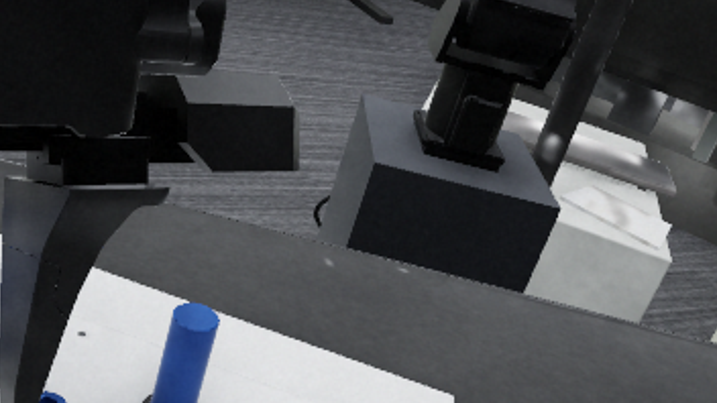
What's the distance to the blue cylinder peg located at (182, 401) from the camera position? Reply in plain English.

The camera is 30 cm from the blue cylinder peg located at (182, 401).

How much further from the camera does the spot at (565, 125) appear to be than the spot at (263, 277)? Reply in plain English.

Just about 77 cm.

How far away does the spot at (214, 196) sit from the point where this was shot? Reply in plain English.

Around 212 cm.

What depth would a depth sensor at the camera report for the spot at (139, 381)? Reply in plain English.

32 cm from the camera.

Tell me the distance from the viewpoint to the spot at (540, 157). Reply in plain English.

124 cm, roughly.

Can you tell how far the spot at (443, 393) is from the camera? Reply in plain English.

Estimated at 39 cm.

